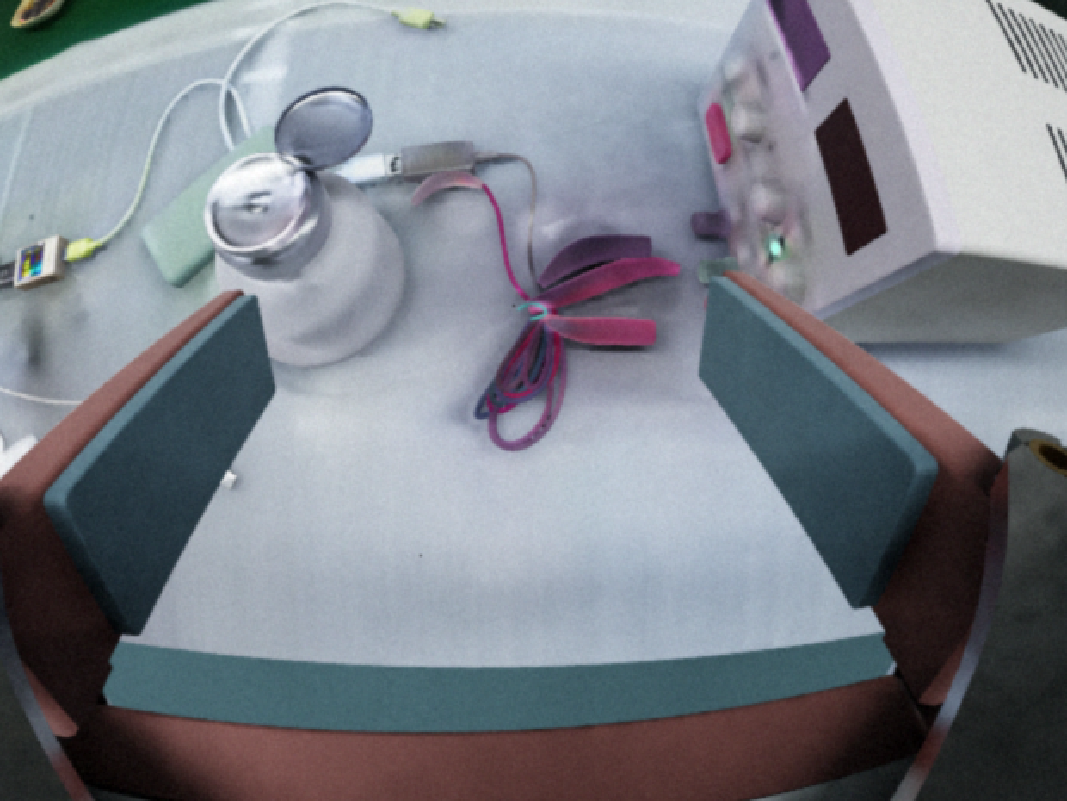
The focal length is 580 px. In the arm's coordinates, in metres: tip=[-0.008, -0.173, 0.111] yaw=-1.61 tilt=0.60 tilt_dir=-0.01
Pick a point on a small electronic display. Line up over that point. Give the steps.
Small electronic display: pixel (40, 257)
Going straight down, the gripper lands at: (494, 400)
Offset right in the picture ≈ -0.273 m
Offset up in the picture ≈ 0.105 m
Picture right, in the arm's axes = (cos(yaw), sin(yaw)) = (cos(-1.61), sin(-1.61)) = (-0.039, -0.999)
Picture up, in the arm's axes = (-sin(yaw), cos(yaw)) = (0.999, -0.039)
Move = offset right × picture right + offset up × picture up = -0.273 × (-0.039, -0.999) + 0.105 × (0.999, -0.039) = (0.116, 0.269) m
New position = tip + move = (-0.008, -0.173) + (0.116, 0.269) = (0.108, 0.096) m
Length of the move = √(0.116² + 0.269²) = 0.293 m
Lined up before the move (within 0.02 m)? 0.293 ≥ 0.02, so no
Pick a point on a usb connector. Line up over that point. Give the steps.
Usb connector: pixel (362, 167)
Going straight down, the gripper lands at: (494, 400)
Offset right in the picture ≈ -0.063 m
Offset up in the picture ≈ 0.124 m
Picture right, in the arm's axes = (cos(yaw), sin(yaw)) = (cos(-1.61), sin(-1.61)) = (-0.039, -0.999)
Picture up, in the arm's axes = (-sin(yaw), cos(yaw)) = (0.999, -0.039)
Move = offset right × picture right + offset up × picture up = -0.063 × (-0.039, -0.999) + 0.124 × (0.999, -0.039) = (0.126, 0.058) m
New position = tip + move = (-0.008, -0.173) + (0.126, 0.058) = (0.118, -0.115) m
Length of the move = √(0.126² + 0.058²) = 0.139 m
Lined up before the move (within 0.02 m)? 0.139 ≥ 0.02, so no
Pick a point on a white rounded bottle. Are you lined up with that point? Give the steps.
White rounded bottle: pixel (265, 217)
Going straight down, the gripper lands at: (494, 400)
Offset right in the picture ≈ -0.078 m
Offset up in the picture ≈ 0.061 m
Picture right, in the arm's axes = (cos(yaw), sin(yaw)) = (cos(-1.61), sin(-1.61)) = (-0.039, -0.999)
Picture up, in the arm's axes = (-sin(yaw), cos(yaw)) = (0.999, -0.039)
Move = offset right × picture right + offset up × picture up = -0.078 × (-0.039, -0.999) + 0.061 × (0.999, -0.039) = (0.064, 0.076) m
New position = tip + move = (-0.008, -0.173) + (0.064, 0.076) = (0.056, -0.097) m
Length of the move = √(0.064² + 0.076²) = 0.099 m
Lined up (within 0.02 m)? 0.099 ≥ 0.02, so no
